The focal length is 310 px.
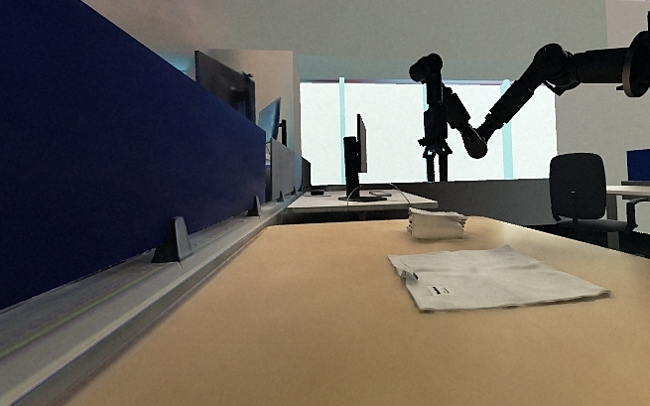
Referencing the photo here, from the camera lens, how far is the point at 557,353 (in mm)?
312

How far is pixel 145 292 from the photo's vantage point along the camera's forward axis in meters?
0.47

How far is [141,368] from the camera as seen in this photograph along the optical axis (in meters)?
0.38

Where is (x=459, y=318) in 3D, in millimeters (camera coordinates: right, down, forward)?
(187, 149, 410)

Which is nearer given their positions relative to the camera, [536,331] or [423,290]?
[536,331]

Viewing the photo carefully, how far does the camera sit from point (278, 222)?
1610mm

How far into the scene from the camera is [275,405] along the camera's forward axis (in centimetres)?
29.7

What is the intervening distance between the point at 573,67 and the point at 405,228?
0.72m

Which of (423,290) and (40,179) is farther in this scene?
(423,290)

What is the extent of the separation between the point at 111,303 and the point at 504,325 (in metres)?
0.47

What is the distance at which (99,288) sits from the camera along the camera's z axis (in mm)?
459

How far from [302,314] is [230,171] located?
53.6 centimetres

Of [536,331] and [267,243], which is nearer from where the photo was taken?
[536,331]

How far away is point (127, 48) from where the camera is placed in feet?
1.44

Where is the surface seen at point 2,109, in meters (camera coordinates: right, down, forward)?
(-0.259, -0.083, 0.295)

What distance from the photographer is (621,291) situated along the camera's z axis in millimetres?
437

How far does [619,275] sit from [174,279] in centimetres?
75.7

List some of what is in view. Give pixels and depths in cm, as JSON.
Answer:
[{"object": "flat white towel", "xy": [425, 272], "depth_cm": 58.3}, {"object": "white cloth", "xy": [422, 223], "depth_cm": 86.8}, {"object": "monitor", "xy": [354, 159], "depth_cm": 178.7}]
